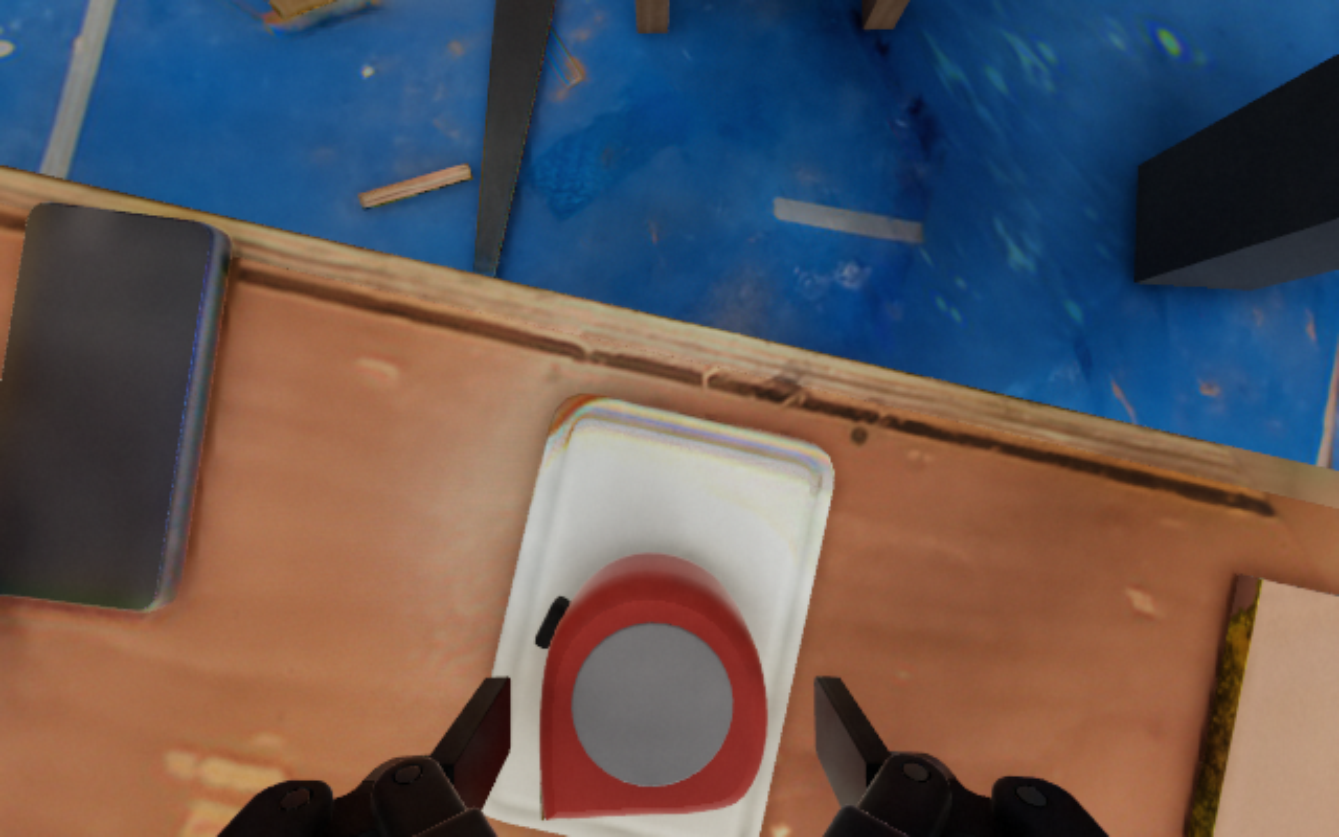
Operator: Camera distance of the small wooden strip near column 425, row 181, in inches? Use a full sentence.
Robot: The range from the camera to the small wooden strip near column 425, row 181 is 21.5 inches.
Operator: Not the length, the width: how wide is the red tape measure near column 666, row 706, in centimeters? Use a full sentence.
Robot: The breadth of the red tape measure near column 666, row 706 is about 6.9 centimeters.
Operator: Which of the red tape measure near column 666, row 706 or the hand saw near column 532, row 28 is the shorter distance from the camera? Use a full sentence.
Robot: The nearer to the camera, of the red tape measure near column 666, row 706 and the hand saw near column 532, row 28, is the red tape measure.
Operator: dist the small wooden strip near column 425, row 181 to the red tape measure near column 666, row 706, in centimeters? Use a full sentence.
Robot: The distance from the small wooden strip near column 425, row 181 to the red tape measure near column 666, row 706 is 58.2 centimeters.
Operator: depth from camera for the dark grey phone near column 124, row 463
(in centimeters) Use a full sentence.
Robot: The dark grey phone near column 124, row 463 is at a depth of 19.9 centimeters.
